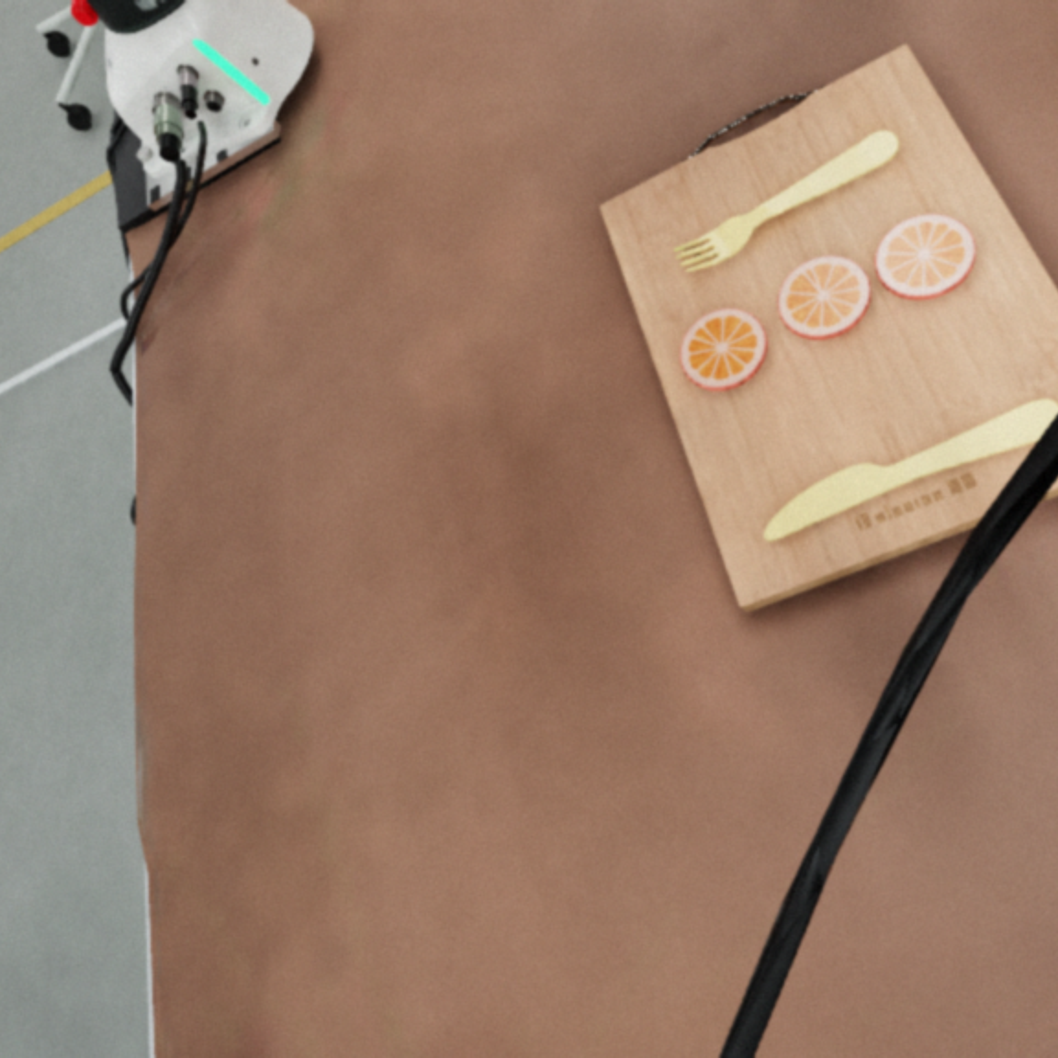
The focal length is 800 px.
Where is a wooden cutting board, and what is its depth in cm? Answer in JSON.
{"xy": [1016, 348], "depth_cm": 46.3}
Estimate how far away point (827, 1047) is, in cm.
41.5
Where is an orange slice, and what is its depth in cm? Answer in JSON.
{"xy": [928, 254], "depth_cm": 49.2}
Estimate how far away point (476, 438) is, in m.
0.604
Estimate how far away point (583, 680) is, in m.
0.519
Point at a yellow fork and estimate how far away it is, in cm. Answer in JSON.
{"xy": [849, 169], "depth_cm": 52.9}
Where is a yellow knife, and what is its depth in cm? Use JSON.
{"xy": [994, 434], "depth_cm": 45.0}
